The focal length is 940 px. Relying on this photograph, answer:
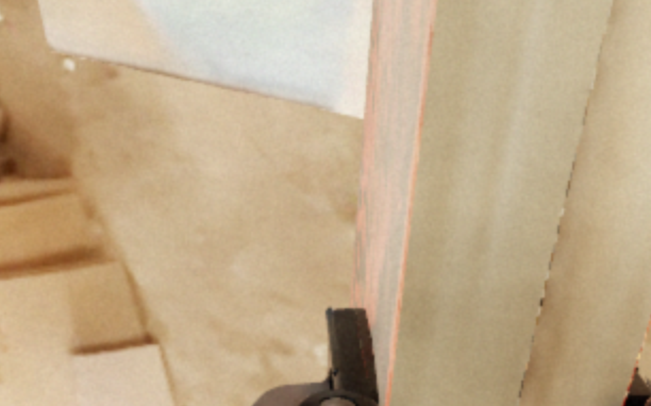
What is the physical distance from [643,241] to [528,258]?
0.017m

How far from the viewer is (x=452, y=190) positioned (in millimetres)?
100

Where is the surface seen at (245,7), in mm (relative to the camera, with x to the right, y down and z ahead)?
(-43, -105, 514)

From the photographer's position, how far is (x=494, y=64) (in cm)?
9.2

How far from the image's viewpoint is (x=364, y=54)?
0.483 meters

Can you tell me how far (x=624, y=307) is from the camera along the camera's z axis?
0.118 m

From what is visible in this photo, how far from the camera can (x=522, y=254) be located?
0.345 feet

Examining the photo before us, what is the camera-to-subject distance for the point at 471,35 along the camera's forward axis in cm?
9.1

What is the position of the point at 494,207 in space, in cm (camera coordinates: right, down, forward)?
(1.8, 0.0, 10.2)

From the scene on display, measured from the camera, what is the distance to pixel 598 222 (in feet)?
0.364

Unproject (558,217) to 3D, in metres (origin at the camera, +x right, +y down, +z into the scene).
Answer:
(0.025, 0.002, 0.102)

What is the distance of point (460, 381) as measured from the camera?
116mm

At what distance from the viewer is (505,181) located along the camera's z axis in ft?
0.327
